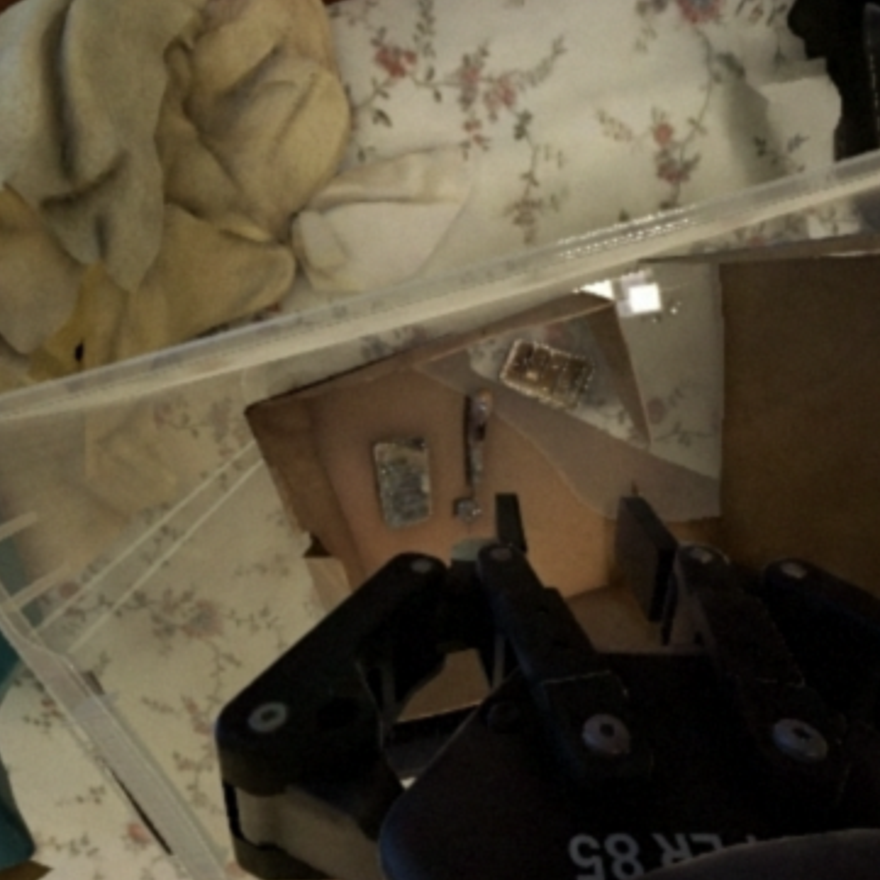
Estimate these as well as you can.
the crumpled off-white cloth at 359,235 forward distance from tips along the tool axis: 10.7 in
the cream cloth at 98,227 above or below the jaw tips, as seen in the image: Above
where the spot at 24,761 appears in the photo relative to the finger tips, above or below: Below
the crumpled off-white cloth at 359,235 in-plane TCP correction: Left by 4.4 in, up by 4.1 in
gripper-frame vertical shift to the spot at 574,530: Down by 5.8 in
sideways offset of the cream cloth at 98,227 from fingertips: Left by 8.9 in
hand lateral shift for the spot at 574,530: Right by 2.7 in
